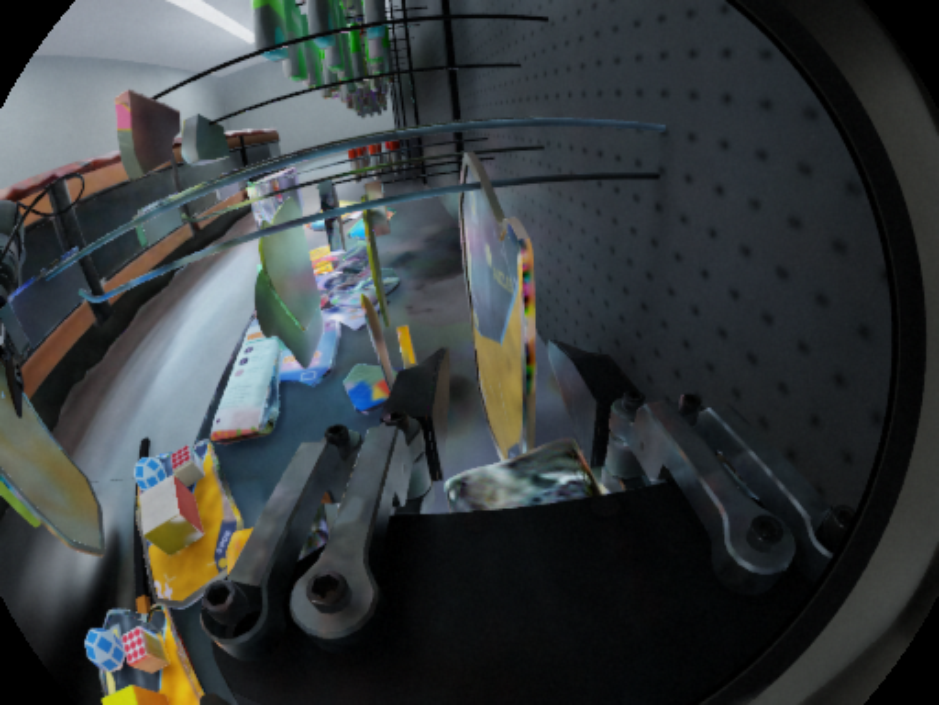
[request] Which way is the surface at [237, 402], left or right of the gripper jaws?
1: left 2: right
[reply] 1
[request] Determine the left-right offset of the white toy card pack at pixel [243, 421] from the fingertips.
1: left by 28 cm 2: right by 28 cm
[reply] 1
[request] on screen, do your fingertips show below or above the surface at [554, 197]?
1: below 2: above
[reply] 1
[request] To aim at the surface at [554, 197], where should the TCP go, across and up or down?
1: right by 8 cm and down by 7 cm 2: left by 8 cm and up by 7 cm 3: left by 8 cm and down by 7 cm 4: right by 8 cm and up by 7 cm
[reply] 4
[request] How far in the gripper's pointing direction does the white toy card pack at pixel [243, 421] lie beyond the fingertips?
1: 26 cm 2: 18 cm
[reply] 2
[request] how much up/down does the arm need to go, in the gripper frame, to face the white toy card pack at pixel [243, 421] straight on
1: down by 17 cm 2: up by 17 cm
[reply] 1
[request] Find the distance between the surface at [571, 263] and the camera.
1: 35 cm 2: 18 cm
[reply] 1
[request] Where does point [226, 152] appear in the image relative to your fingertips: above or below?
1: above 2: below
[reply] 1
